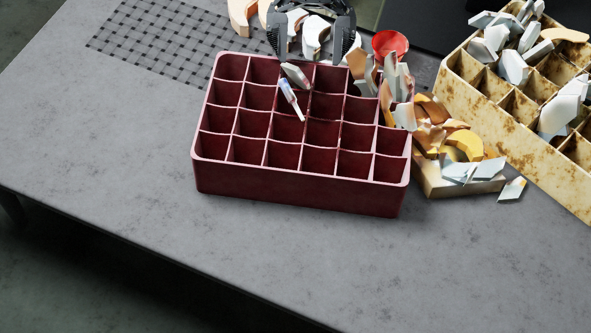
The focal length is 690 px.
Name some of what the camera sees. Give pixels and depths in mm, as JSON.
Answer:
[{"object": "grey four-sided slab", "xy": [485, 171], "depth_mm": 1344}, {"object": "shiny brown polygonal block", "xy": [433, 135], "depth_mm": 1380}]

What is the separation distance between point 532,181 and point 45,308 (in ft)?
3.692

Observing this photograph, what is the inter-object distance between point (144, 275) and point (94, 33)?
23.04 inches

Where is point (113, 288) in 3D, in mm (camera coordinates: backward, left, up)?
(-1628, 433, -290)

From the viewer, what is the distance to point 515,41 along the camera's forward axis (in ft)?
4.837

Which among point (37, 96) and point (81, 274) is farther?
point (81, 274)

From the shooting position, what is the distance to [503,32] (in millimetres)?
1370

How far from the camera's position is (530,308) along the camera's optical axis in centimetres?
125.9

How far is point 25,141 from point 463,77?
3.095ft

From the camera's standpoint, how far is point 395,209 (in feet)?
4.330

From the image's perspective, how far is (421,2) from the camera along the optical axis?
5.938ft

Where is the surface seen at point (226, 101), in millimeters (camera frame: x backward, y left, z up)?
(-1436, 145, 137)

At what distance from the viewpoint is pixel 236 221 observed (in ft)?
4.396

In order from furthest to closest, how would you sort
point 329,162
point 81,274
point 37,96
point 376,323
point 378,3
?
point 378,3
point 81,274
point 37,96
point 329,162
point 376,323

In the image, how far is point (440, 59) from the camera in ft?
5.206

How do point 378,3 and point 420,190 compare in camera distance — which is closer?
point 420,190

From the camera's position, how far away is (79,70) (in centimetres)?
153.8

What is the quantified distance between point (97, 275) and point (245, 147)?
573 mm
